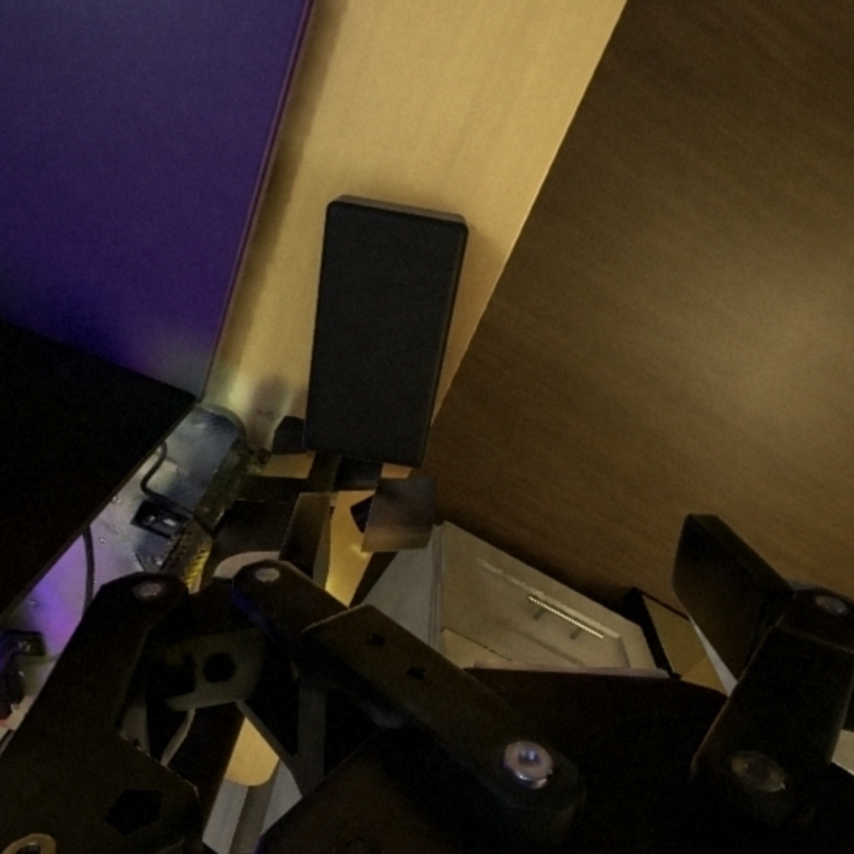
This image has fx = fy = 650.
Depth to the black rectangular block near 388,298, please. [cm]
It's 34.8 cm away.
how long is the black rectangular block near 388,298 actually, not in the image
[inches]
Around 5.7 in long.
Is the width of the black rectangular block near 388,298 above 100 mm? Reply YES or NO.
NO.
